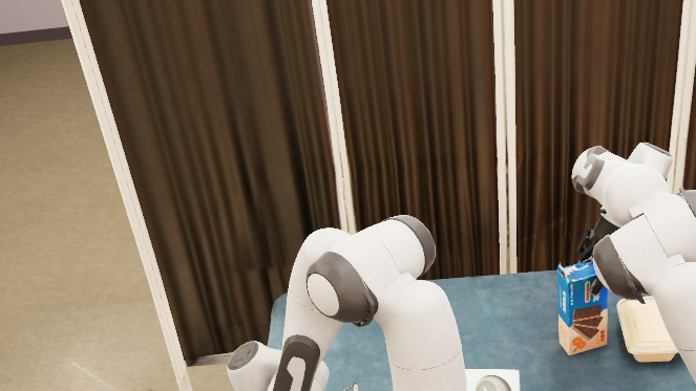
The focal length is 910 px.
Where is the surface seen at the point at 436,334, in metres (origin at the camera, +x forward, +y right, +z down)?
(1.294, 0.126, 0.199)

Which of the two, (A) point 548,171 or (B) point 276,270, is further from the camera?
(B) point 276,270

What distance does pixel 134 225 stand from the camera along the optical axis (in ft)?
8.153

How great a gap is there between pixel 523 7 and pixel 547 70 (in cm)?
18.8

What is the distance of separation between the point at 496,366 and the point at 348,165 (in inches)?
28.44

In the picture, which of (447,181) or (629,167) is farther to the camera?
(447,181)

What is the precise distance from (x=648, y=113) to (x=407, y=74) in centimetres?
66.6

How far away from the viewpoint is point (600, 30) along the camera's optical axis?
227.5 centimetres

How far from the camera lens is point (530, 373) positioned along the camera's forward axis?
6.615ft

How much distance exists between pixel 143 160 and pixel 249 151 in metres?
0.279

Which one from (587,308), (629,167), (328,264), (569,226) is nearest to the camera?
(328,264)

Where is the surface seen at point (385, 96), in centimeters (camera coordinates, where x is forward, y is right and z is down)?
(236.6, 9.8, -25.7)

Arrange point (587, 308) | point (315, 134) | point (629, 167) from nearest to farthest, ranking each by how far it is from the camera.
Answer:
point (629, 167)
point (587, 308)
point (315, 134)

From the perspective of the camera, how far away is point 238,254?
262.4 cm

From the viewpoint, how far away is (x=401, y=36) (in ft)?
7.455

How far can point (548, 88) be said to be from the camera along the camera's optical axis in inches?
93.00

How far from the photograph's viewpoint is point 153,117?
7.729 ft

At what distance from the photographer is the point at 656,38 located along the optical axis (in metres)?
2.307

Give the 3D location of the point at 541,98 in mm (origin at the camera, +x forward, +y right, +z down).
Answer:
(2377, 507, -256)

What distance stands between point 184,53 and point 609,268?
4.205 feet

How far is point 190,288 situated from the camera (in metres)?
2.662

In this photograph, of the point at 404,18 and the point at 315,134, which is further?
the point at 315,134

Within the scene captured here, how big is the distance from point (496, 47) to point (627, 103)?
15.86 inches
